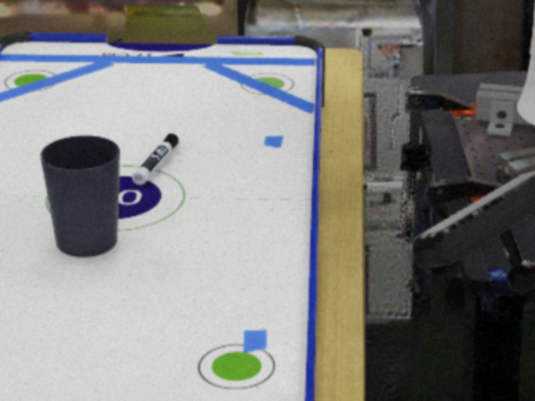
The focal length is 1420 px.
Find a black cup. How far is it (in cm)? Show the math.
Location: (73, 192)
Opposite edges: (79, 135), (79, 257)
Size in the image = 257 - 135 = 122 px
Actual size ≈ 14.0 cm
Distance = focal length × actual size / size in the image = 1420 × 14.0 / 122 = 163.0 cm
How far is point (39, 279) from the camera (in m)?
1.578
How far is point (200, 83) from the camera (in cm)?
206.0
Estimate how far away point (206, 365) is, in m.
1.434
